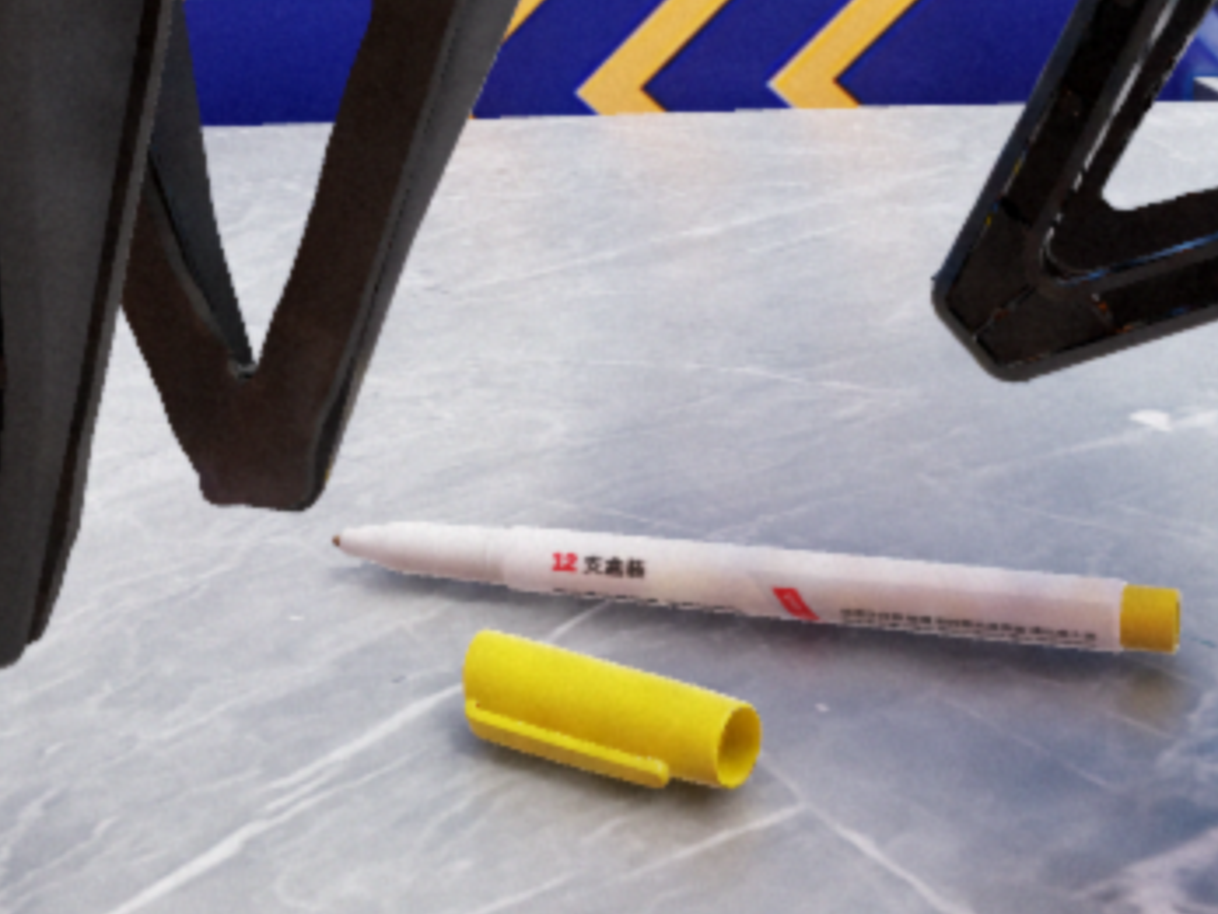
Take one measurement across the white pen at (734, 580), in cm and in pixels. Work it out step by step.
Real size ≈ 12.9 cm
Opposite edges: (332, 543), (1178, 621)
Apparent size = √((1178 − 332)² + (621 − 543)²) = 850 px
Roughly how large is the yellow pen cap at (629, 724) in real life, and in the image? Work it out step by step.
Real size ≈ 4.0 cm
Opposite edges: (462, 677), (755, 760)
Apparent size = √((755 − 462)² + (760 − 677)²) = 305 px
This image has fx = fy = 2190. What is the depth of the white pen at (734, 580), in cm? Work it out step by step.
Depth = focal length × real size / apparent size = 2190 × 12.9 / 850 = 33.2 cm
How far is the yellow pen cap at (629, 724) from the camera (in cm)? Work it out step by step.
Depth = focal length × real size / apparent size = 2190 × 4.0 / 305 = 28.7 cm
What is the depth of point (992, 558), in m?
0.35
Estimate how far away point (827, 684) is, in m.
0.30
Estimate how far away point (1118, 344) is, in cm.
25.9
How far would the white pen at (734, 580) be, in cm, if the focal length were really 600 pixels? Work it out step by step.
Depth = focal length × real size / apparent size = 600 × 12.9 / 850 = 9.1 cm
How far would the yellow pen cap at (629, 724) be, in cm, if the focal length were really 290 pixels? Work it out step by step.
Depth = focal length × real size / apparent size = 290 × 4.0 / 305 = 3.8 cm
